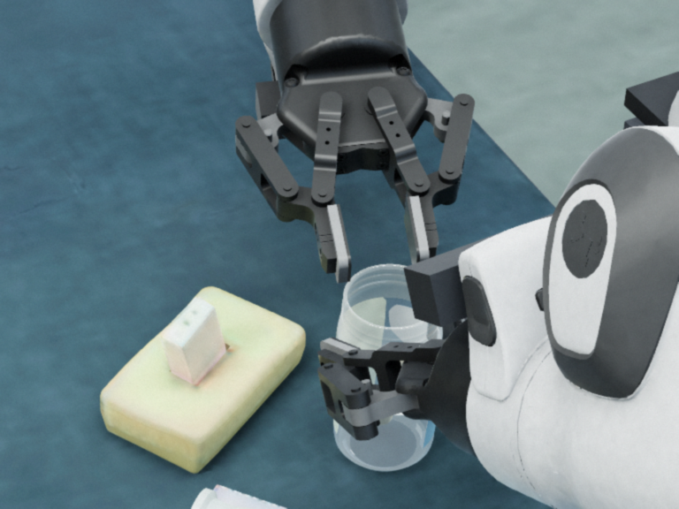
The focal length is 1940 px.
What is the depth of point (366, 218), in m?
1.251
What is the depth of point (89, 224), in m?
1.241
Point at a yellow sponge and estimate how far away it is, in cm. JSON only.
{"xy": [159, 421], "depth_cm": 107.2}
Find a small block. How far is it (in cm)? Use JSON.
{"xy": [188, 351], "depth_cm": 107.3}
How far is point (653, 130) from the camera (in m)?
0.791
